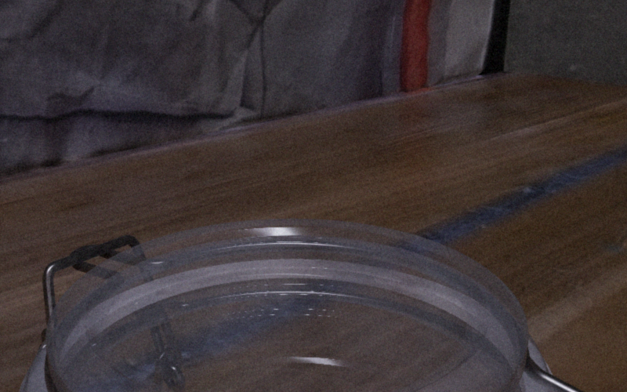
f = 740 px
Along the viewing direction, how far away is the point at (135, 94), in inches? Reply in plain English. The point at (135, 94) lies at roughly 21in from the camera.
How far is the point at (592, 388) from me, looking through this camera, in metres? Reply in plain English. In this image, the depth of the point at (592, 388) is roughly 0.25m.
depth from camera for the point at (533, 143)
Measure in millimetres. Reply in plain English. In camera coordinates, the point at (533, 143) has a depth of 550mm.
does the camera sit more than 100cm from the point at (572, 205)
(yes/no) No
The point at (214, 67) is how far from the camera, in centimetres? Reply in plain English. The point at (214, 67) appears at a camera distance of 58cm.
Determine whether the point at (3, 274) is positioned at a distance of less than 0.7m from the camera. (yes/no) Yes
